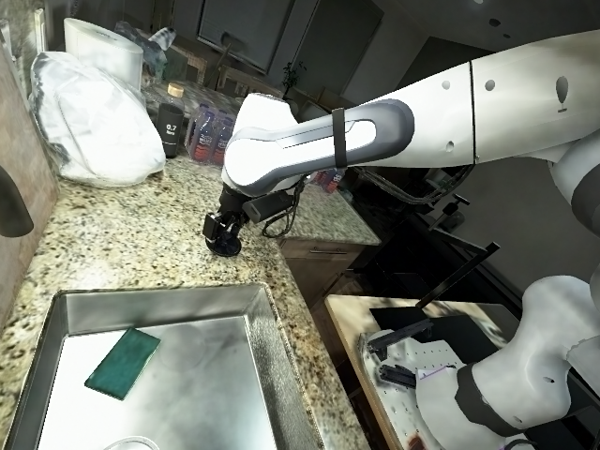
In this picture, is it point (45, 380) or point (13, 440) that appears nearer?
point (13, 440)

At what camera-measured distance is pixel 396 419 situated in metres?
0.549

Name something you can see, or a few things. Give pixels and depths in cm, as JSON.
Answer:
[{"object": "black bottle", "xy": [175, 108], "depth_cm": 72.8}, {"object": "paper towel roll", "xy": [117, 52], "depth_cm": 54.7}, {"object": "white plastic bag", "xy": [118, 141], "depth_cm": 51.2}, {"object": "green sponge", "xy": [132, 362], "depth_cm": 46.4}]

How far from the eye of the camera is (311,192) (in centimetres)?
117.2

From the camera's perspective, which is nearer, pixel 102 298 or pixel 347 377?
pixel 102 298

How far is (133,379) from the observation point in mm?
446

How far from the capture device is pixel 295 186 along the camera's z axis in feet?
1.354

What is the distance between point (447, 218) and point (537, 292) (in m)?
1.693

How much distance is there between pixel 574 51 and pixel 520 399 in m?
0.514

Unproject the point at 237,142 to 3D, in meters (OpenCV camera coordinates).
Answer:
(-0.088, -0.113, 0.327)

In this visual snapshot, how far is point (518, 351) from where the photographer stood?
45.3 centimetres

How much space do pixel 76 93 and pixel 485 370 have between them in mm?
962

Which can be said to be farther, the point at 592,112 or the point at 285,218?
the point at 285,218

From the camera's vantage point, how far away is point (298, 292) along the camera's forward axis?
2.083 ft

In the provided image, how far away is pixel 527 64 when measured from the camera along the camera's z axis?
22.7 cm

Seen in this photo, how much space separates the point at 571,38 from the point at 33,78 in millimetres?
807

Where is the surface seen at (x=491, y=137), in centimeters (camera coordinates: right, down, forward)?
(18.7, -8.6, 25.2)

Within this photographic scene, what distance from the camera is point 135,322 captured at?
50.7 cm
